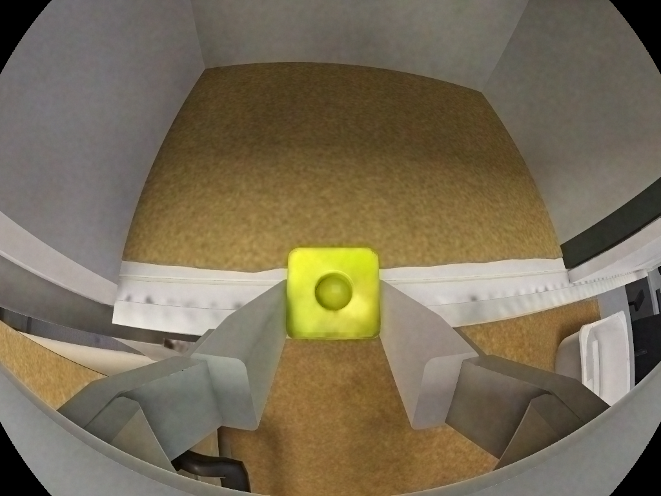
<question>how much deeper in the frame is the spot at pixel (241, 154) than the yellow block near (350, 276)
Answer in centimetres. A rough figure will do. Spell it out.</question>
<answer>Fourteen centimetres.</answer>
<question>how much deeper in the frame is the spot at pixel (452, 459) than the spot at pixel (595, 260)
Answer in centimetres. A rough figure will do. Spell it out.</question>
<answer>Fifteen centimetres.</answer>
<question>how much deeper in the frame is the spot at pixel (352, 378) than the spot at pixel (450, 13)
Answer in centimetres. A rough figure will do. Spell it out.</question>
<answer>Fifteen centimetres.</answer>
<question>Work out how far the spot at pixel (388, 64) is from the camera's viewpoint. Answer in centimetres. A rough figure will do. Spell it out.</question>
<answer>Thirty-two centimetres.</answer>
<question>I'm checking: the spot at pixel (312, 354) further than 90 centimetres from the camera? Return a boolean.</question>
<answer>False</answer>
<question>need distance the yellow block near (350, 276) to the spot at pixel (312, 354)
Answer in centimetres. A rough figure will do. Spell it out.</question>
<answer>Thirty-four centimetres.</answer>
